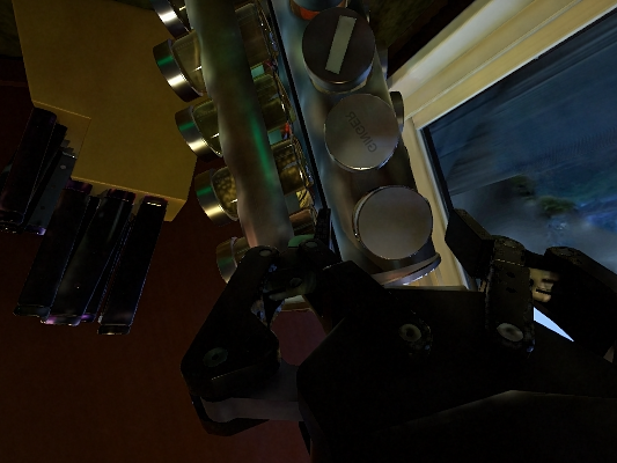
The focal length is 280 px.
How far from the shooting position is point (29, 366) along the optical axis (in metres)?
0.298

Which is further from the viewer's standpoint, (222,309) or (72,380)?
(72,380)

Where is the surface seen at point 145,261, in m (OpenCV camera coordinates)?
(-0.145, 0.027, 0.266)

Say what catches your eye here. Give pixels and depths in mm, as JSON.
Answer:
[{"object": "knife", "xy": [147, 227], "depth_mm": 271}]

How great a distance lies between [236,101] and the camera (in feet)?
0.652

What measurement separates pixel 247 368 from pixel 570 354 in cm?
8.3

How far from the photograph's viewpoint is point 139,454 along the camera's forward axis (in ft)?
1.053

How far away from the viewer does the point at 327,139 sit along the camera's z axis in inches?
6.47

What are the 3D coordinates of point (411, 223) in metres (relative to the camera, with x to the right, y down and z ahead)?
(0.060, -0.004, 0.157)

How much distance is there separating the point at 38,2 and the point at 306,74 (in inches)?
10.02

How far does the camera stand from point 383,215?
0.158 metres

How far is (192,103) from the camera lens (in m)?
0.313

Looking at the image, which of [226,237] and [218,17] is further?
[226,237]

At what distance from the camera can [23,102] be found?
342 mm

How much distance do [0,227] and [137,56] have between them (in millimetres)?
195

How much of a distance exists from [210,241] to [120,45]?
0.232 m

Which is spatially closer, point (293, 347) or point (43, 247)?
point (43, 247)

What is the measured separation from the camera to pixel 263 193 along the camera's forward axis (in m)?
0.193
